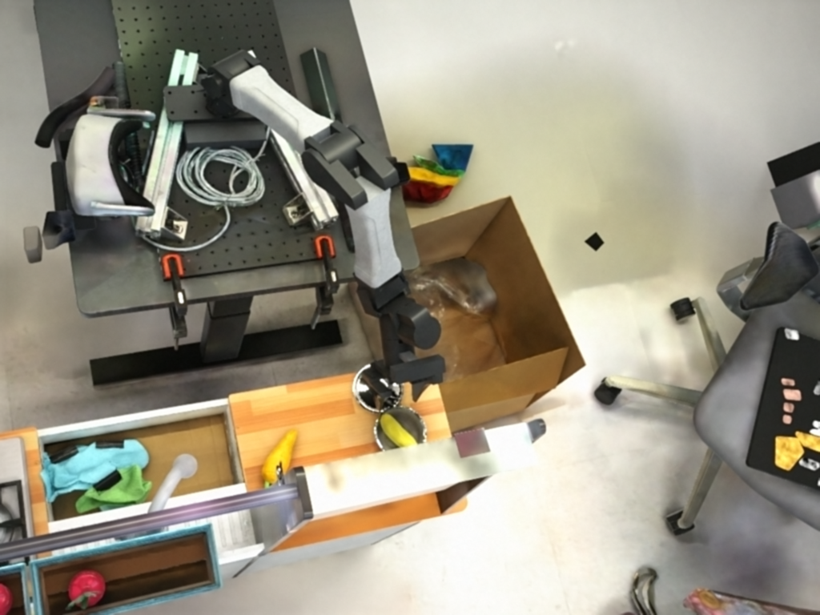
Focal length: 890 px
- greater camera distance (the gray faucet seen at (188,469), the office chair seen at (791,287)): the office chair
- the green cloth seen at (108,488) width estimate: 0.06 m
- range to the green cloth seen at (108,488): 1.52 m
